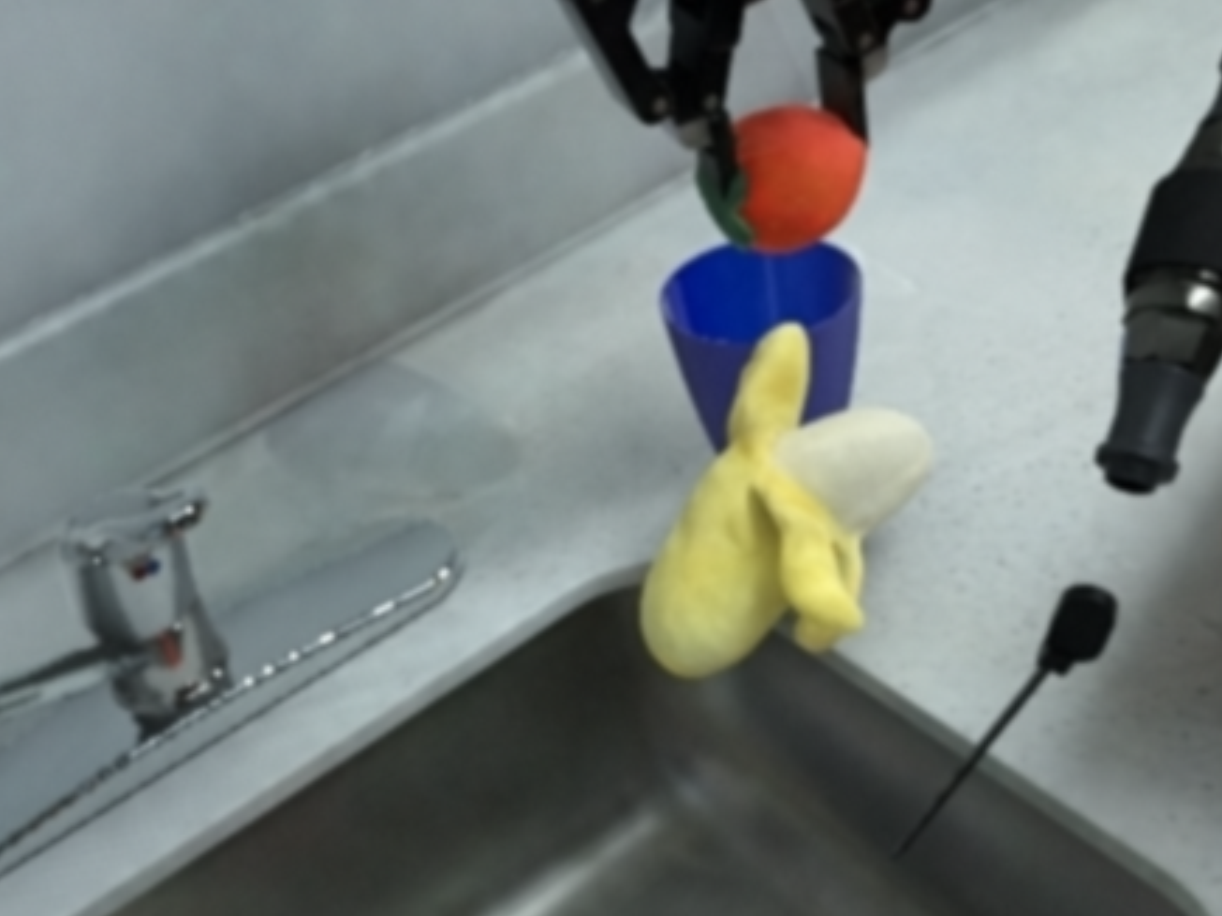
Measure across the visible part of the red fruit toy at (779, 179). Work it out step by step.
Actual size ≈ 5.6 cm
Edges: (725, 234), (839, 119)
Size in pixels = √((839 - 725)² + (234 - 119)²) = 162 px
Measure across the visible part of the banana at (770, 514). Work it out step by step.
Actual size ≈ 6.1 cm
Edges: (699, 481), (859, 556)
Size in pixels = √((859 - 699)² + (556 - 481)²) = 177 px
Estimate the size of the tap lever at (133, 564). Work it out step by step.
Actual size ≈ 5.5 cm
Edges: (133, 489), (133, 640)
Size in pixels = 640 - 489 = 151 px
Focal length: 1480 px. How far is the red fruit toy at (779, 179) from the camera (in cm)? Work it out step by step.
Depth = focal length × actual size / size in pixels = 1480 × 5.6 / 162 = 51.2 cm
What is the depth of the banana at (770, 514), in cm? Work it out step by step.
Depth = focal length × actual size / size in pixels = 1480 × 6.1 / 177 = 51.0 cm
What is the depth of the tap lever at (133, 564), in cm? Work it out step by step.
Depth = focal length × actual size / size in pixels = 1480 × 5.5 / 151 = 53.9 cm
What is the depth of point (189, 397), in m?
0.708
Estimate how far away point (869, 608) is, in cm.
53.2
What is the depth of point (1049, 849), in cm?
48.3
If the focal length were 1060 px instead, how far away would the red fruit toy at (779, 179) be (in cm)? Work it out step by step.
Depth = focal length × actual size / size in pixels = 1060 × 5.6 / 162 = 36.6 cm
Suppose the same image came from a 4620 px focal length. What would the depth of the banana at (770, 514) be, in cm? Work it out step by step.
Depth = focal length × actual size / size in pixels = 4620 × 6.1 / 177 = 159.2 cm
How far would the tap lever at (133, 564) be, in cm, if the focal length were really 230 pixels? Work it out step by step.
Depth = focal length × actual size / size in pixels = 230 × 5.5 / 151 = 8.4 cm
